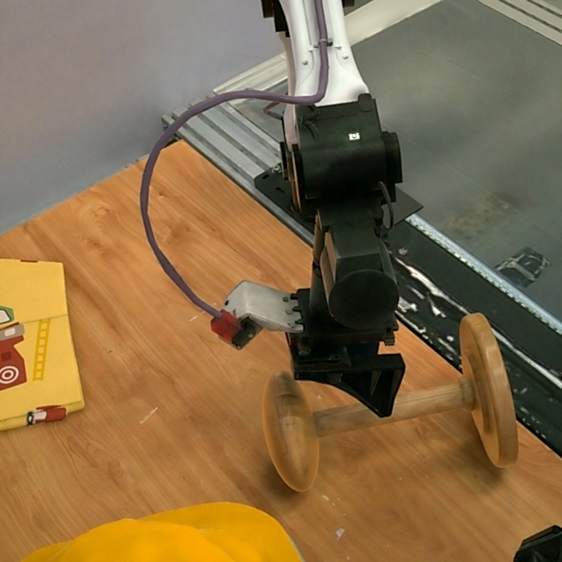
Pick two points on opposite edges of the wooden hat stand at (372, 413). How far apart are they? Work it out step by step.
Real size: about 23.1 cm
Opposite edges: (265, 435), (509, 386)
Apparent size = sqrt((509 - 265)^2 + (435 - 386)^2) = 249 px
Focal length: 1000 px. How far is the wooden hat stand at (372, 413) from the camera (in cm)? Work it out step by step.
Depth = focal length * real size / apparent size = 1000 * 23.1 / 249 = 92.8 cm
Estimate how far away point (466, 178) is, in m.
1.31
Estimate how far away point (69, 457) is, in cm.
106.8
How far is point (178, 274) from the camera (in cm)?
85.1
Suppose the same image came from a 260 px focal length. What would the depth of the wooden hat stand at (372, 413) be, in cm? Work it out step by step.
Depth = focal length * real size / apparent size = 260 * 23.1 / 249 = 24.1 cm
